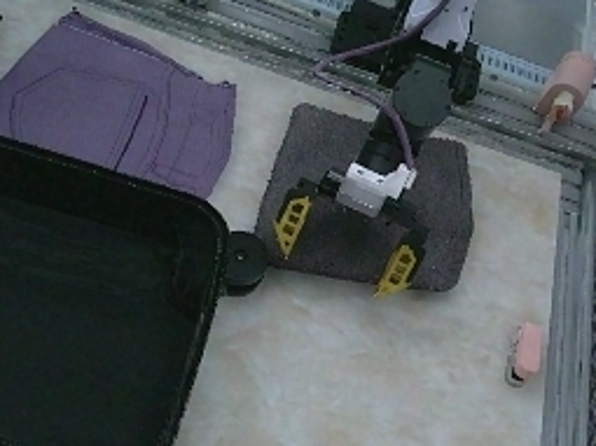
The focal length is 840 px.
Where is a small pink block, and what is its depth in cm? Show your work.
Location: (531, 335)
Edge pixels: (518, 387), (530, 323)
Span in the image = sqrt((530 - 518)^2 + (387 - 323)^2) = 65 px
Actual span ≈ 7.2 cm
Depth = focal length * actual span / span in the image = 840 * 7.2 / 65 = 93.0 cm
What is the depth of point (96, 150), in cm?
89.5
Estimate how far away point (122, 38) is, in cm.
98.1
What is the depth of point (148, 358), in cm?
78.9
